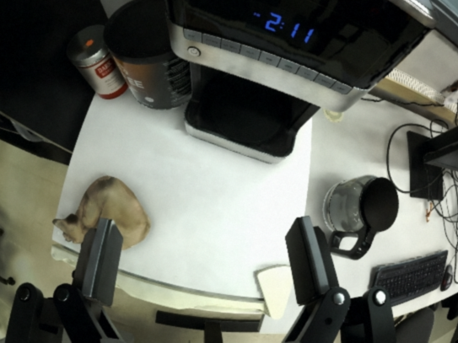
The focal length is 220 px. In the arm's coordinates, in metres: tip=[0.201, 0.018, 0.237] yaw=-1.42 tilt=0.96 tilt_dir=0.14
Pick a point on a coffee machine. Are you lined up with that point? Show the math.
Coffee machine: pixel (336, 40)
Spot straight below the gripper: (204, 210)
Gap right in the image ~ 0.088 m
Gap up in the image ~ 0.098 m
Image right, in the arm's axes = (cos(yaw), sin(yaw)) = (cos(-1.42), sin(-1.42)) = (0.150, -0.989)
Image up, in the arm's axes = (-sin(yaw), cos(yaw)) = (0.989, 0.150)
Move = gap right * image right + gap up * image up = 0.088 * (0.150, -0.989) + 0.098 * (0.989, 0.150) = (0.110, -0.072) m
Target = tip + move = (0.201, 0.018) + (0.110, -0.072) = (0.311, -0.054) m
Distance to move = sqrt(0.110**2 + (-0.072)**2) = 0.131 m
Lined up (within 0.02 m)? 0.131 >= 0.02, so no
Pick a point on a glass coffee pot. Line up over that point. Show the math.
Glass coffee pot: pixel (366, 206)
Spot straight below the gripper: (204, 210)
Gap right in the image ~ 0.326 m
Gap up in the image ~ -0.018 m
Image right, in the arm's axes = (cos(yaw), sin(yaw)) = (cos(-1.42), sin(-1.42)) = (0.150, -0.989)
Image up, in the arm's axes = (-sin(yaw), cos(yaw)) = (0.989, 0.150)
Move = gap right * image right + gap up * image up = 0.326 * (0.150, -0.989) + (-0.018) * (0.989, 0.150) = (0.031, -0.325) m
Target = tip + move = (0.201, 0.018) + (0.031, -0.325) = (0.232, -0.307) m
Distance to move = sqrt(0.031**2 + (-0.325)**2) = 0.326 m
Already lined up (within 0.02 m)? 0.326 >= 0.02, so no
